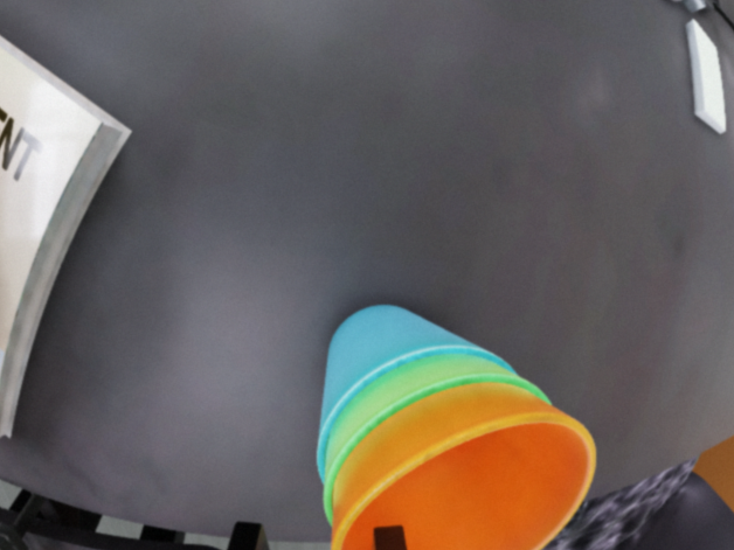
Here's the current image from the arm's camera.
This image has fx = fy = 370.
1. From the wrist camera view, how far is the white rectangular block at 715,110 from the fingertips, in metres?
Approximately 0.423m
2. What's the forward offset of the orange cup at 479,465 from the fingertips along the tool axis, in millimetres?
Approximately 47mm
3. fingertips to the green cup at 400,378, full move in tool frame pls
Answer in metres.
Right 0.022m, up 0.036m and forward 0.029m
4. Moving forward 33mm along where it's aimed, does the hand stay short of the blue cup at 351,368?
Yes
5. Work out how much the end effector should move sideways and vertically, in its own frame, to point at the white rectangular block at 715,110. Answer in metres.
Right 0.340m and up 0.196m
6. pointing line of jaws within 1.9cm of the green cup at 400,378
No
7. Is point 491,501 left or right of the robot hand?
Right
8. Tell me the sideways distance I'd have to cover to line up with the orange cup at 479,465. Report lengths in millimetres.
Right 61mm
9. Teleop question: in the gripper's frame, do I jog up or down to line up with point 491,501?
Down
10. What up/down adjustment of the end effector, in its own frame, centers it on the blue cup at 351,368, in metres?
Up 0.029m
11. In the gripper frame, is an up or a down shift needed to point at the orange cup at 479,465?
Down
